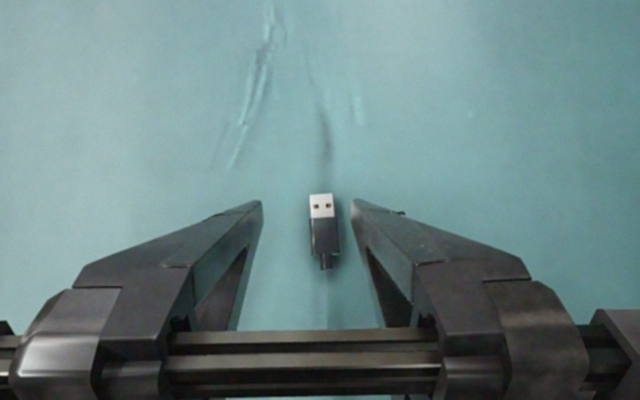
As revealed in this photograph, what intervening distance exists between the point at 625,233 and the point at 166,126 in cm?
24.0

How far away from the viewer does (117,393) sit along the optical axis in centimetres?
7.8

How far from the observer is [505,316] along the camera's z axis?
0.079 m

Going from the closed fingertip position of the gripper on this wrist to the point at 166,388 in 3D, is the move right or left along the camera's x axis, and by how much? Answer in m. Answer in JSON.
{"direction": "left", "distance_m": 0.025}

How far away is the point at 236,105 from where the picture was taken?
22.4 centimetres

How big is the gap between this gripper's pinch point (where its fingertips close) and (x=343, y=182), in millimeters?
53

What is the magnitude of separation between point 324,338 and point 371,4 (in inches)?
8.23

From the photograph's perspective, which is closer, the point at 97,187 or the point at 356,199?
the point at 356,199

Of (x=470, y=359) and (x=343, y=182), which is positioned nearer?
(x=470, y=359)

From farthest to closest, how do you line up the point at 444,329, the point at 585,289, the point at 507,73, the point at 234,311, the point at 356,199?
the point at 507,73, the point at 585,289, the point at 356,199, the point at 234,311, the point at 444,329

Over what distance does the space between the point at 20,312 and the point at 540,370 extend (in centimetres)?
22.5

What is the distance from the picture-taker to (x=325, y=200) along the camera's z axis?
203 millimetres

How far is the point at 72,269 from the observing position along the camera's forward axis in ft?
0.669

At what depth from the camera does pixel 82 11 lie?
241 millimetres

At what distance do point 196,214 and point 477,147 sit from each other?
0.149 metres

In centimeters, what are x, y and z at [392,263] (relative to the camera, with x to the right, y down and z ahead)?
(1.9, 1.7, 10.8)

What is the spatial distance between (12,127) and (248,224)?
0.170m

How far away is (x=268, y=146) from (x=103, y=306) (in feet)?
0.473

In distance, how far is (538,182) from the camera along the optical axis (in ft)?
0.685

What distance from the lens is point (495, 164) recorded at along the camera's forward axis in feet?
0.694

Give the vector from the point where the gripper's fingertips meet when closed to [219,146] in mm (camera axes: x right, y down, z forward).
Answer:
(-48, -32, 55)

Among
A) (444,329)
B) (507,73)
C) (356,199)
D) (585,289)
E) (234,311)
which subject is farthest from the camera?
(507,73)

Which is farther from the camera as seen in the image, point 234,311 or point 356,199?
point 356,199

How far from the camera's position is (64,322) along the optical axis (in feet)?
0.261

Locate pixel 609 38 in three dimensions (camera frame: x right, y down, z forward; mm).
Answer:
(160, -90, 228)

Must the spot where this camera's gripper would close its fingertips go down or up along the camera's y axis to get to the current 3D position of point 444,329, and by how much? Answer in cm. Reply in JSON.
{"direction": "down", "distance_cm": 2.0}

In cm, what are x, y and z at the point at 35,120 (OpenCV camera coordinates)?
(-15.5, -4.3, 22.4)
